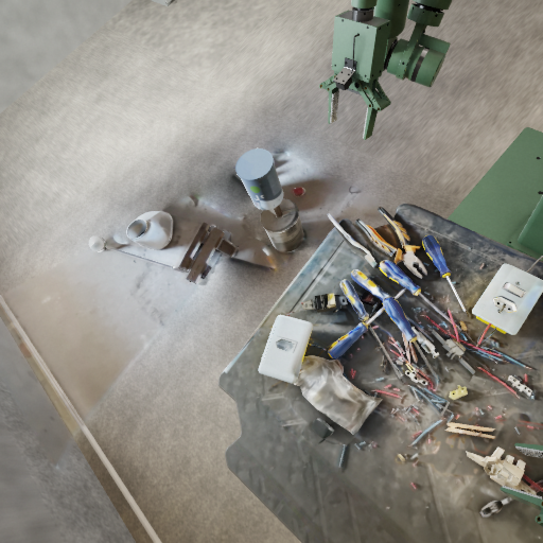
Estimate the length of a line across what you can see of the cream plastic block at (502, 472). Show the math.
Actual size ≈ 4.6 cm
Endpoints: (497, 482), (512, 457)
Size in the image = √((512 - 497)² + (482 - 457)²) = 29 px
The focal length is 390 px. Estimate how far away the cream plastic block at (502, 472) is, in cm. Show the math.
Depth = focal length · actual size / size in the image = 390 · 4.6 / 29 = 61.9 cm
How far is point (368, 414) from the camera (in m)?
0.695
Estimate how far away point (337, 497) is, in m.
0.663
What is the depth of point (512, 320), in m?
0.662
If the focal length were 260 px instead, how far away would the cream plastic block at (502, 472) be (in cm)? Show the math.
Depth = focal length · actual size / size in the image = 260 · 4.6 / 29 = 41.2 cm
